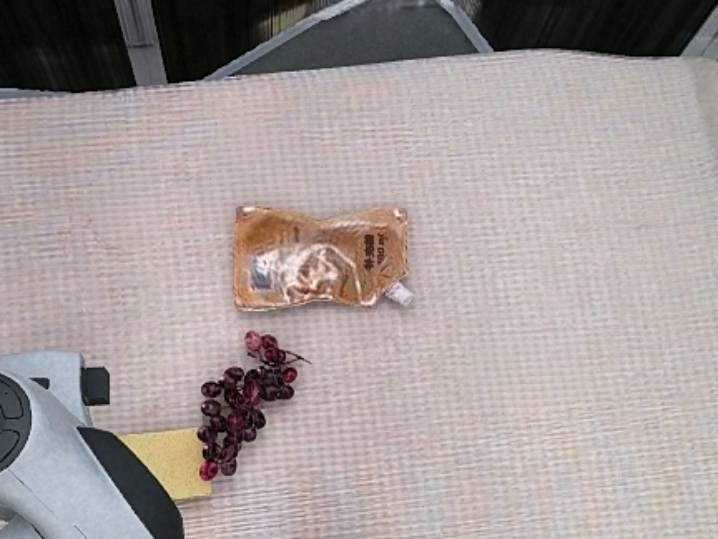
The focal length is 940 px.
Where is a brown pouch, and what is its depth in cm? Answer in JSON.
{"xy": [368, 248], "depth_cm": 99.1}
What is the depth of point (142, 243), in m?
0.992
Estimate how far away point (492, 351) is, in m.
0.999
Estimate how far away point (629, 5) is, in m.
1.417
